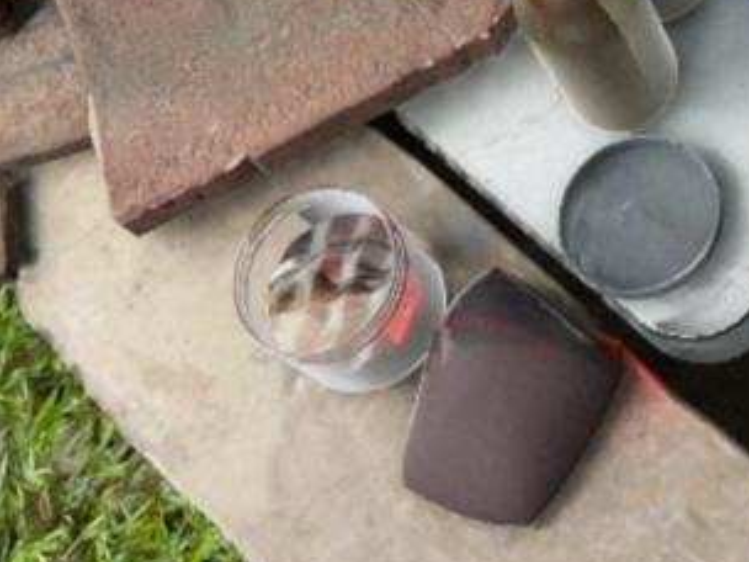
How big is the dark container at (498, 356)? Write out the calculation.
Actual span ≈ 14.1 cm
Endpoints: (441, 504), (559, 308)
Apparent span = √((559 - 441)² + (504 - 308)²) = 229 px
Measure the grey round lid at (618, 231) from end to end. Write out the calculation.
Actual span ≈ 11.0 cm
Endpoints: (569, 265), (709, 172)
Apparent span = √((709 - 569)² + (265 - 172)²) = 168 px
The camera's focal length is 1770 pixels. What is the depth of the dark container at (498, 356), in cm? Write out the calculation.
Depth = focal length · actual span / apparent span = 1770 · 14.1 / 229 = 109.0 cm
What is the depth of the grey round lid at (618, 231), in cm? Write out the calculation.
Depth = focal length · actual span / apparent span = 1770 · 11.0 / 168 = 115.9 cm
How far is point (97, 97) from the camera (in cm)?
126.1
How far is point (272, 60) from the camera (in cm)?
122.8
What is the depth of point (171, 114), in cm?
123.6
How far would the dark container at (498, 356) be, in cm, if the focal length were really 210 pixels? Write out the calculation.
Depth = focal length · actual span / apparent span = 210 · 14.1 / 229 = 12.9 cm
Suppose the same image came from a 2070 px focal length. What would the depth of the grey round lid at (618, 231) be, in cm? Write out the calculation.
Depth = focal length · actual span / apparent span = 2070 · 11.0 / 168 = 135.5 cm
